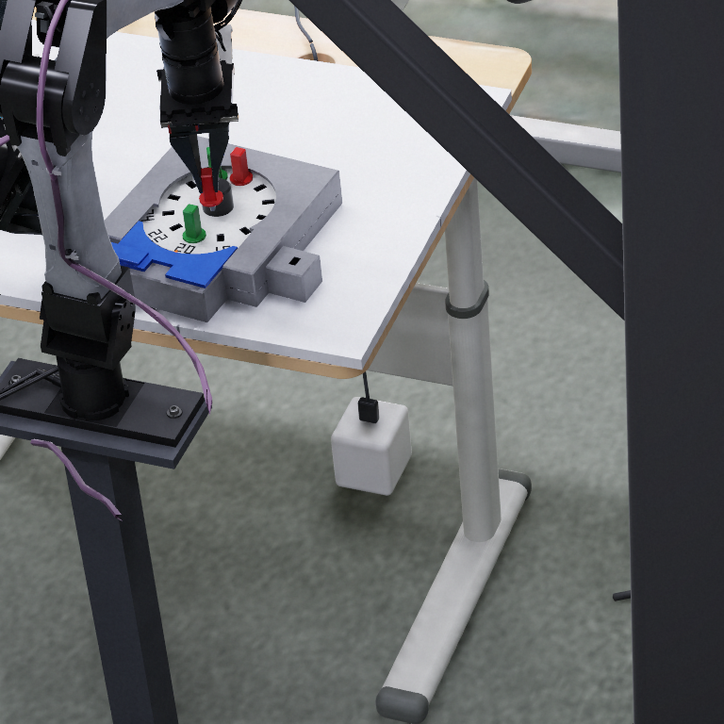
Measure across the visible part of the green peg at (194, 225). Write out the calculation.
Actual size ≈ 4.2 cm
Opposite edges: (194, 204), (194, 242)
Size in the image = 242 - 204 = 38 px
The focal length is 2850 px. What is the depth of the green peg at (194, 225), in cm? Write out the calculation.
Distance = focal length * actual size / size in the image = 2850 * 4.2 / 38 = 315.0 cm
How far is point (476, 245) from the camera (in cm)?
333.5
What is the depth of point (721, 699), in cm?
178.8
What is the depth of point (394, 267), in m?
3.023
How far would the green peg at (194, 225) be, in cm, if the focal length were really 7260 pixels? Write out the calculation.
Distance = focal length * actual size / size in the image = 7260 * 4.2 / 38 = 802.4 cm
